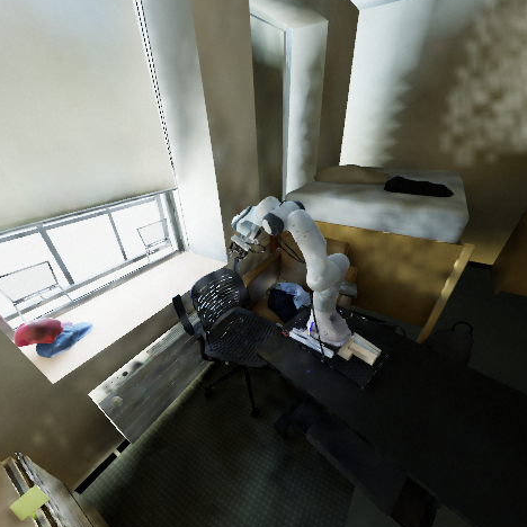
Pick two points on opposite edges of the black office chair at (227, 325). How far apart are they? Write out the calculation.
Real size ≈ 105.0 cm
Opposite edges: (210, 272), (258, 416)
Size in pixels = √((258 − 210)² + (416 − 272)²) = 152 px
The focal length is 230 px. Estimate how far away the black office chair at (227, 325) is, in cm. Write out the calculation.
Distance from the camera = focal length × real size / size in pixels = 230 × 105.0 / 152 = 158.9 cm
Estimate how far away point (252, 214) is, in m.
1.210
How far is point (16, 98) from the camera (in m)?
0.983
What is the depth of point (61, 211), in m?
1.213
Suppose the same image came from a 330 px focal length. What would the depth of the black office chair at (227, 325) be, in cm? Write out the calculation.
Distance from the camera = focal length × real size / size in pixels = 330 × 105.0 / 152 = 228.0 cm
